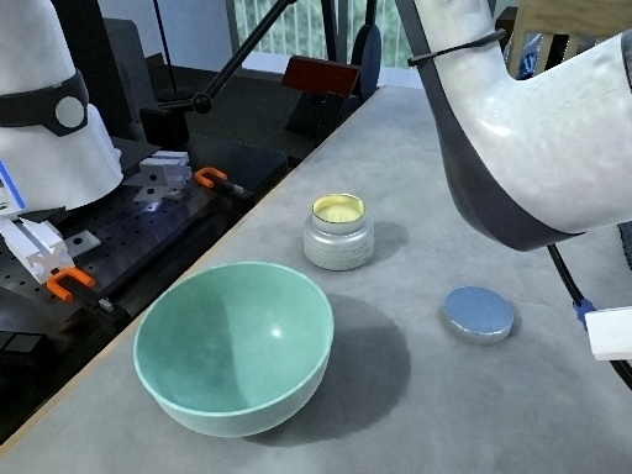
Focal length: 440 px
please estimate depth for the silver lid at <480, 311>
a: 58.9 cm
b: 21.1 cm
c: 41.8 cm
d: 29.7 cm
c

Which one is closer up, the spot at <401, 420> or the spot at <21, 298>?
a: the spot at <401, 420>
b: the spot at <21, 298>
a

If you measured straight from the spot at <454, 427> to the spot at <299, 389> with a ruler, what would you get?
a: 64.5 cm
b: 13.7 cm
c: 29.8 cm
b

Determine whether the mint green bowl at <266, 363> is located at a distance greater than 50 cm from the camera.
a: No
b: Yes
a

